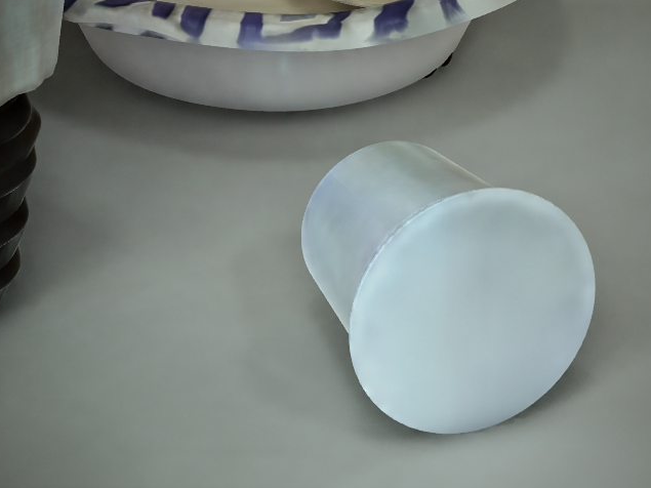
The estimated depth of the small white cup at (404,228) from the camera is 35.9 centimeters.
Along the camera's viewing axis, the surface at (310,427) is 38.3 centimeters out.
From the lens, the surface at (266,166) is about 46.5 centimeters away.
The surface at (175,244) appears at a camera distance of 43.7 centimeters.
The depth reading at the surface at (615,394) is 39.3 centimeters.
